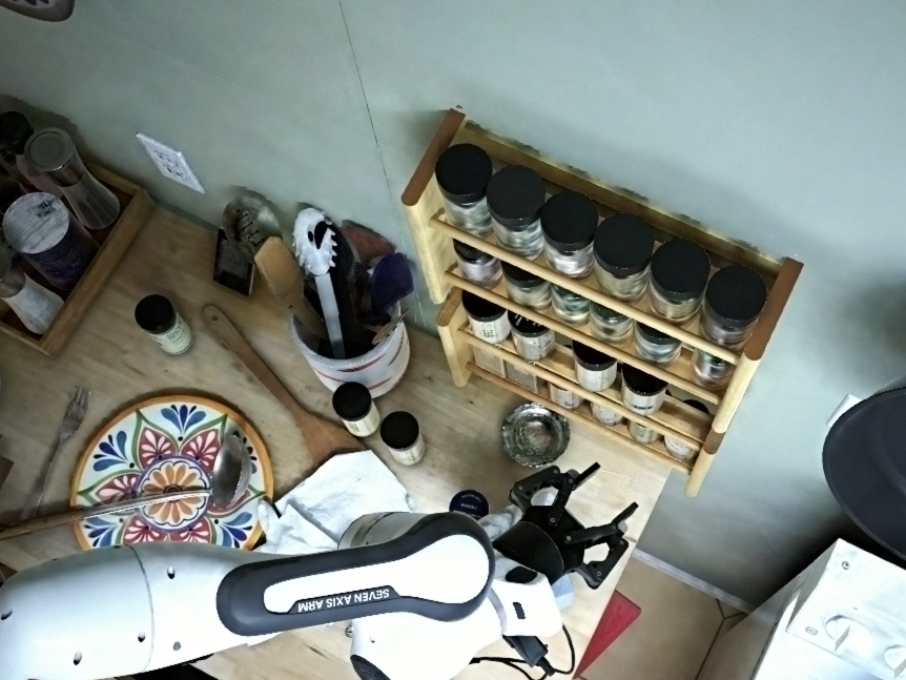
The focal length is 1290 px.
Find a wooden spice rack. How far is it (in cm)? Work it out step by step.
Location: (438, 235)
Opposite edges: (407, 186), (764, 350)
Span in pixels = √((764 - 407)² + (350 - 186)²) = 393 px
True span ≈ 32.3 cm
Depth = focal length · true span / span in pixels = 1290 · 32.3 / 393 = 106.0 cm
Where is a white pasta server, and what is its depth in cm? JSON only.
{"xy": [325, 289], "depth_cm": 159.7}
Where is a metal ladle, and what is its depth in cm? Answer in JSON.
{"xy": [226, 494], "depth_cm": 171.7}
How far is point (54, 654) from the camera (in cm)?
102.4
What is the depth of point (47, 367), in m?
1.790
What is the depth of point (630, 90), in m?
0.924
